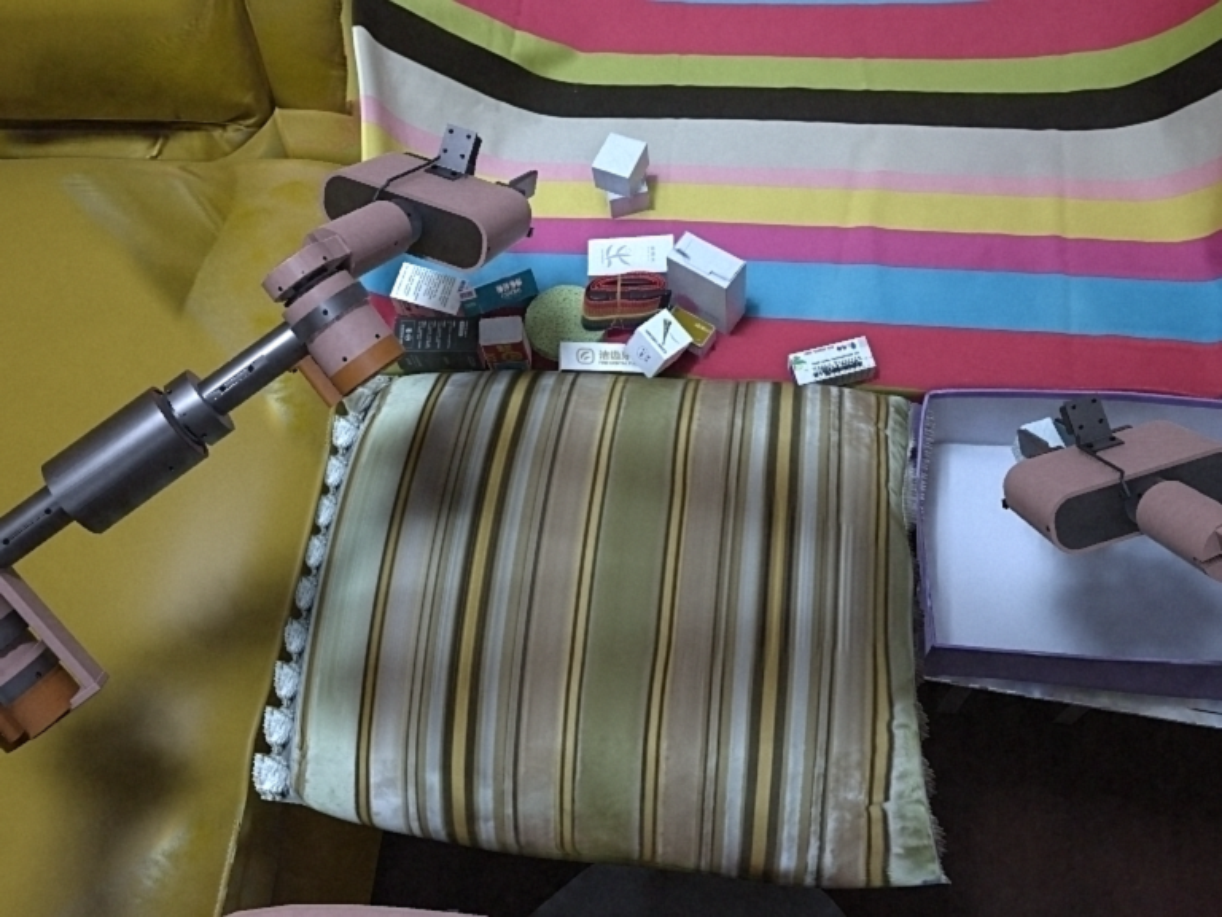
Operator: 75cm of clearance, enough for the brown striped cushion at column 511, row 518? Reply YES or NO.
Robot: YES
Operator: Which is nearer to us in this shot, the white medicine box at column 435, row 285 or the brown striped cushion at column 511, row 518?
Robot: The brown striped cushion
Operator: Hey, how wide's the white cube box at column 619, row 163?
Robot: Around 4.9cm
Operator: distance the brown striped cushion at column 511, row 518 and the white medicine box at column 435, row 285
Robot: Around 27.9cm
